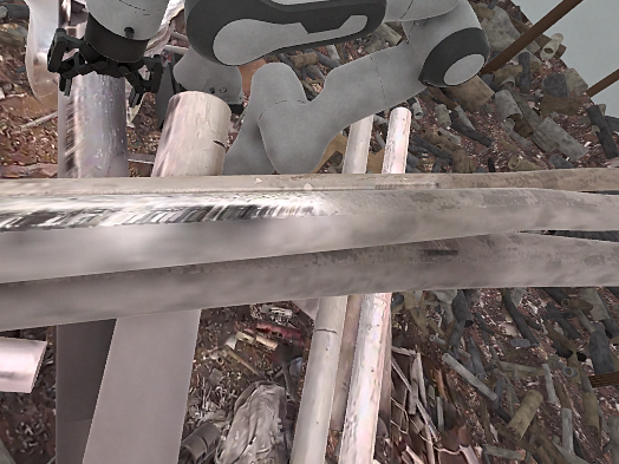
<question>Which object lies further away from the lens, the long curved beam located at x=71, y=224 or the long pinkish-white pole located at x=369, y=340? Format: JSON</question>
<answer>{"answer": "long pinkish-white pole"}</answer>
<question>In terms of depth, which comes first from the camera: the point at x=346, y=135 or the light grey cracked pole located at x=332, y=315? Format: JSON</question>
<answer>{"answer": "light grey cracked pole located at x=332, y=315"}</answer>
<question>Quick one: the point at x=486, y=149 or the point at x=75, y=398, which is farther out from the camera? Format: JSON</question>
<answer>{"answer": "point at x=486, y=149"}</answer>
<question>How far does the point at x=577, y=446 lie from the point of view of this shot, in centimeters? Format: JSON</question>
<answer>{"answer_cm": 142.9}</answer>
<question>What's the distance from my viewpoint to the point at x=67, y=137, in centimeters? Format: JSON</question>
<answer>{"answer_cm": 66.5}</answer>
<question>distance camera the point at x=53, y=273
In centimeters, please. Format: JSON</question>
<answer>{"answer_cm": 33.9}</answer>
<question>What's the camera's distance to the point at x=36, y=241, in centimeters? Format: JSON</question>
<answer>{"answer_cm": 31.8}</answer>
